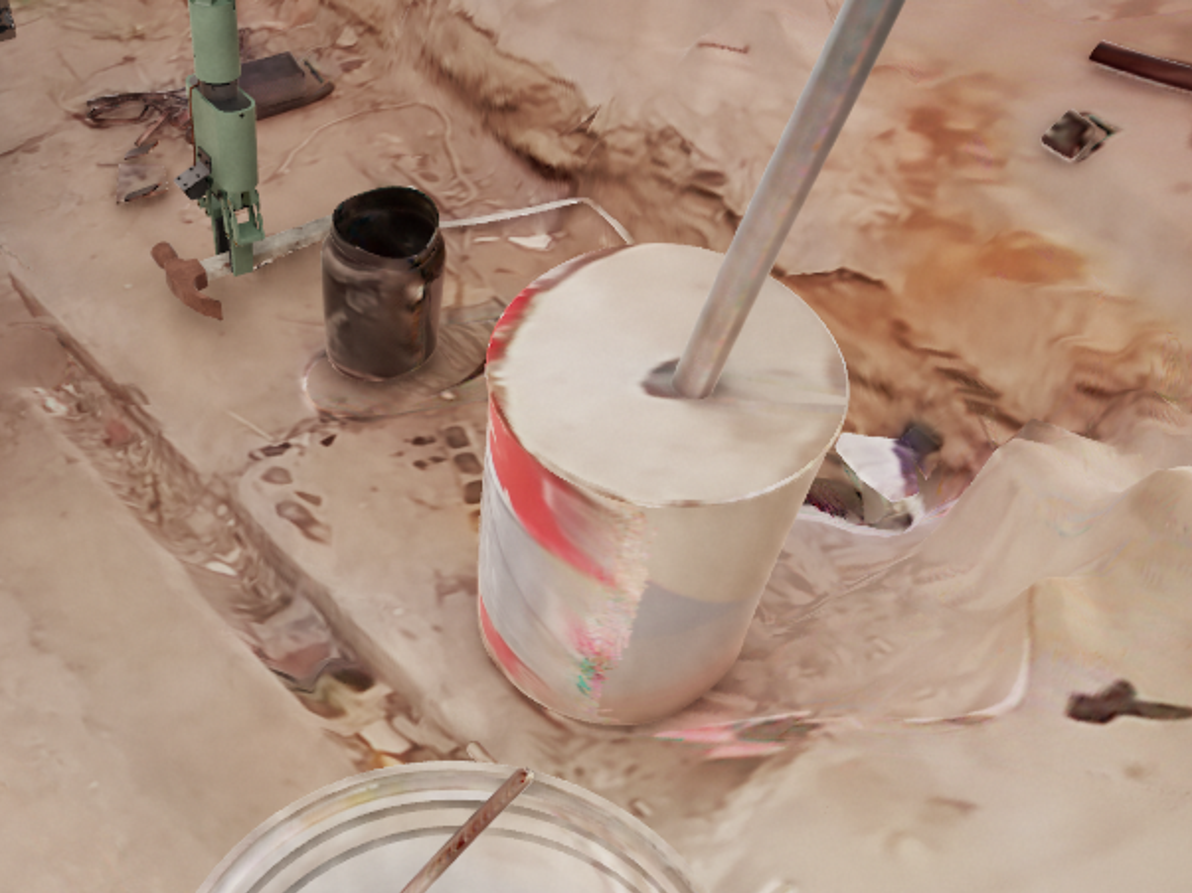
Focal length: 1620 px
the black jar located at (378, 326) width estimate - 12 cm
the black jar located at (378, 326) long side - 20 cm
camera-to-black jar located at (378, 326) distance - 165 cm
